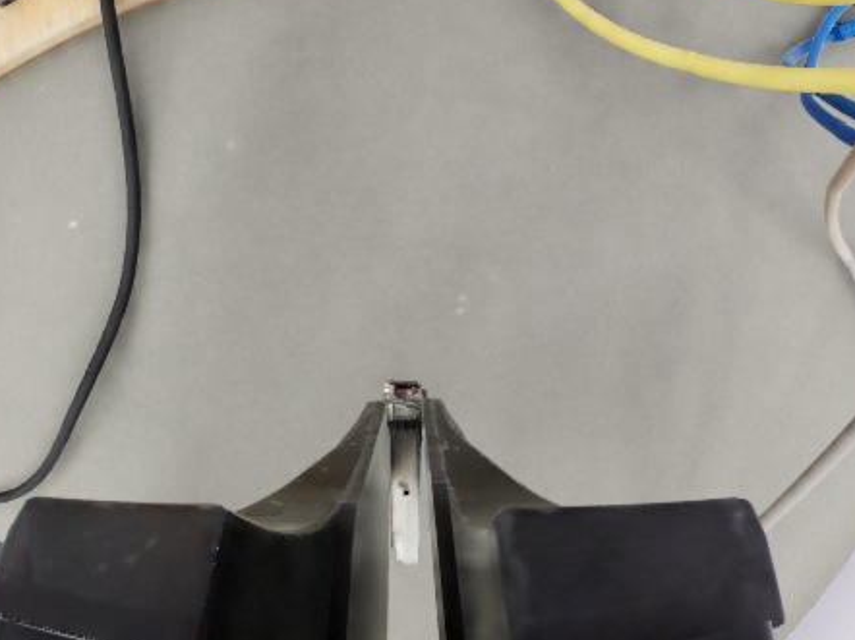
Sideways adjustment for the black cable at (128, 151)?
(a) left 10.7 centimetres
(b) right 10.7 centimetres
(a)

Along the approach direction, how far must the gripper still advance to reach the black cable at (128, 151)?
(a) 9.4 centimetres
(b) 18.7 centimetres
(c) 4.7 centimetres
(a)

